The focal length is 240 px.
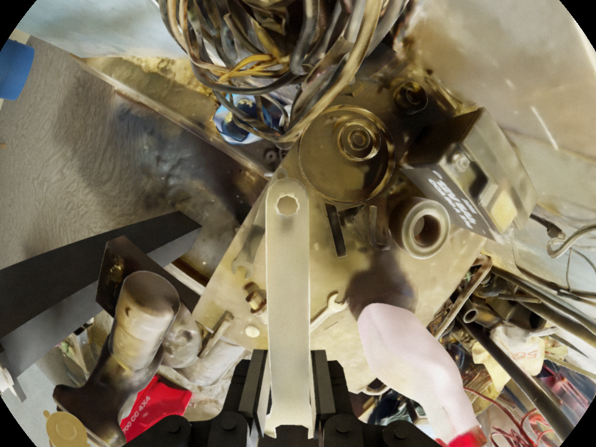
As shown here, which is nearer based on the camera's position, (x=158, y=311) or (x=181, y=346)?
(x=158, y=311)

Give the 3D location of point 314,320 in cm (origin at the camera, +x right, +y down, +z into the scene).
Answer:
(2.0, 12.2, 27.9)

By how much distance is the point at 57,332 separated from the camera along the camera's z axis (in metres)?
0.277

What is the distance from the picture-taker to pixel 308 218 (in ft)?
0.268

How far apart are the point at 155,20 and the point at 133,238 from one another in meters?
0.671

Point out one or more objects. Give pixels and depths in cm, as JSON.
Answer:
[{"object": "grey flat wrench", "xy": [284, 366], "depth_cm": 9.7}, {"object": "small black bracket", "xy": [342, 220], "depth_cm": 25.1}]

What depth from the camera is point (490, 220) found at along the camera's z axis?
154mm

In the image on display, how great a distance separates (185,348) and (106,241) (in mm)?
466

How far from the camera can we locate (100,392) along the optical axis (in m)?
0.177

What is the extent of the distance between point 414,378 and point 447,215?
168mm

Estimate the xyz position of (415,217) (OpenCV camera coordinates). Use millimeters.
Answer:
(119, -6, 220)

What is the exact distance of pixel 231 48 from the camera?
1.110ft

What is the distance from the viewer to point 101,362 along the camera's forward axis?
0.196 m

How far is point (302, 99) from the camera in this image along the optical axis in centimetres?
18.3

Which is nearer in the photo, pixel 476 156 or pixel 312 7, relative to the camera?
pixel 312 7

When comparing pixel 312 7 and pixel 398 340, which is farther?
pixel 398 340

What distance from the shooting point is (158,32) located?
0.484 m

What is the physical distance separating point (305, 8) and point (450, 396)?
29.1cm
